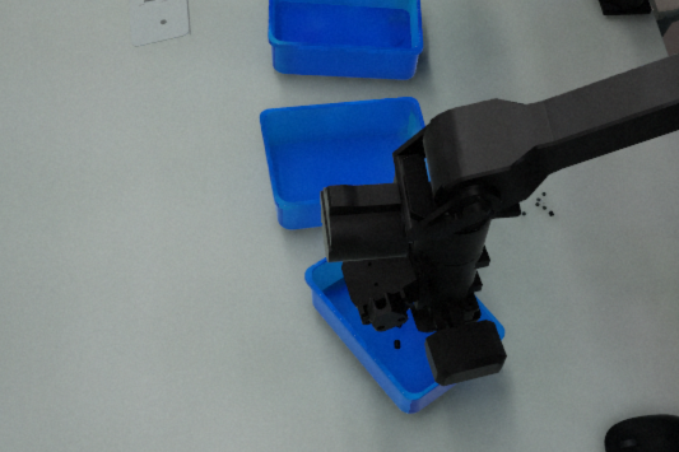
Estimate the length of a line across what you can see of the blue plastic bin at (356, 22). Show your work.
Physical span ≈ 17.0 cm
Edges: (268, 20), (421, 24)
Span in the image = √((421 - 268)² + (24 - 20)²) = 153 px
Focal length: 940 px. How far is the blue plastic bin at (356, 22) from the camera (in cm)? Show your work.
Distance = focal length × physical span / span in the image = 940 × 17.0 / 153 = 104.4 cm
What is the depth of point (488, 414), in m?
0.927
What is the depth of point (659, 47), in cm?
118.3
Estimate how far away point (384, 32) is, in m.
1.119
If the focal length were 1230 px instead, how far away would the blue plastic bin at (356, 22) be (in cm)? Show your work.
Distance = focal length × physical span / span in the image = 1230 × 17.0 / 153 = 136.7 cm
